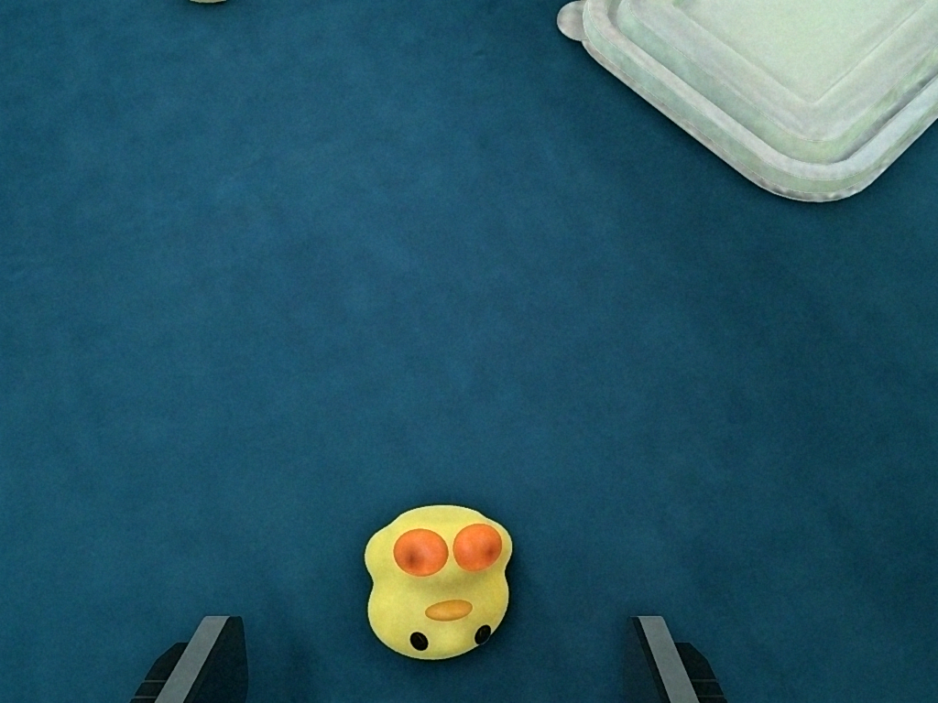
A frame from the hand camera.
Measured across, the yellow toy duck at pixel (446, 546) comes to 3.2 cm.
